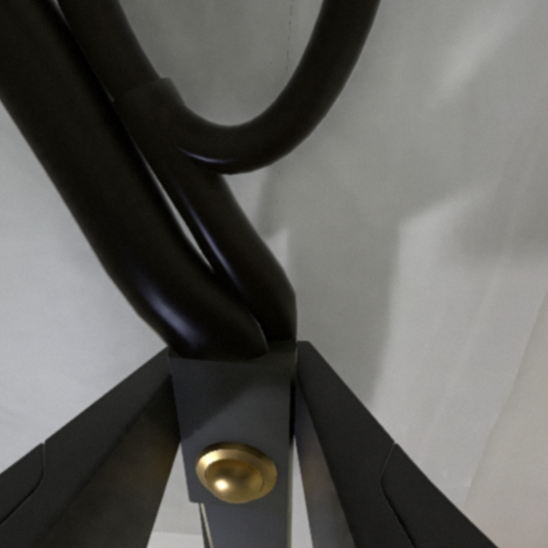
<question>Let me know the depth of the black large scissors located at (90,57). Measure in centimeters. Number only.</question>
<answer>4.7</answer>
<question>Let me know the depth of the point at (141,133). Measure in centimeters. Number only.</question>
<answer>5.0</answer>
<question>Let me know the depth of the point at (414,193). Measure in centimeters. Number only.</question>
<answer>9.8</answer>
<question>Let me know the depth of the point at (303,196). Measure in centimeters. Number only.</question>
<answer>9.9</answer>
<question>Let me know the depth of the point at (349,532). Measure in centimeters. Number only.</question>
<answer>4.3</answer>
<question>Let me know the depth of the point at (373,45). Measure in centimeters. Number only.</question>
<answer>7.8</answer>
<question>Guess how far the point at (419,218) is from the lens. Measure in centimeters. Number only.</question>
<answer>10.2</answer>
<question>Tell me the distance from the camera to the point at (328,243). Measure in centimeters. Number only.</question>
<answer>10.7</answer>
